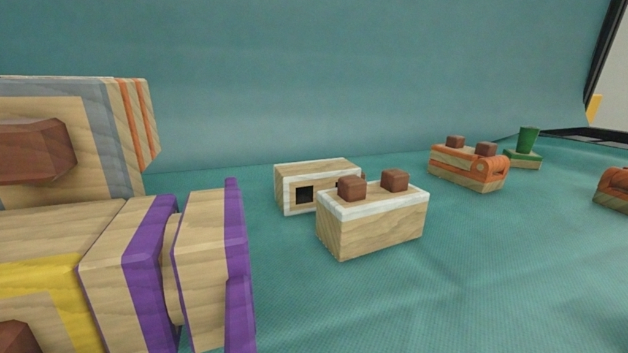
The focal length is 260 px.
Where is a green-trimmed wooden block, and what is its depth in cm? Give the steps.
Location: (524, 141)
Edges: (521, 168), (525, 125)
Size in pixels = sqrt((525 - 521)^2 + (168 - 125)^2) = 43 px
Physical size: about 5.0 cm
Distance = focal length * physical size / size in pixels = 260 * 5.0 / 43 = 30.2 cm
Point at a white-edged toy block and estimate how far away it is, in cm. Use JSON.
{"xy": [368, 222], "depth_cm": 14.2}
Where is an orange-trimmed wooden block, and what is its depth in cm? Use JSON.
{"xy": [452, 165], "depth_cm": 25.5}
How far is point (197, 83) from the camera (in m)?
0.283
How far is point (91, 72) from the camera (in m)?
0.253
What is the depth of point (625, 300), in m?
0.122
